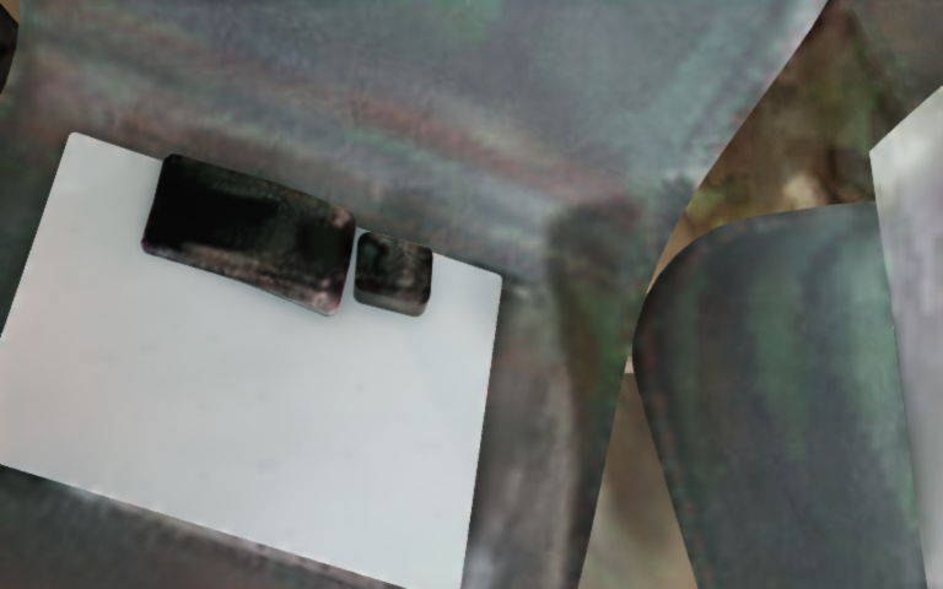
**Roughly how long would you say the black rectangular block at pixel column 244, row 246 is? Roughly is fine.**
About 13 centimeters, I think.

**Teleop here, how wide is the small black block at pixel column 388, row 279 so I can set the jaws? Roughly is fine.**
Around 5 centimeters, I'd say.

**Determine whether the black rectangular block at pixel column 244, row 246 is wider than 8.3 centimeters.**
no

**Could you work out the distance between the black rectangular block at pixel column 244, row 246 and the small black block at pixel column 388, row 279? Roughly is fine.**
Around 9 centimeters, point to point.

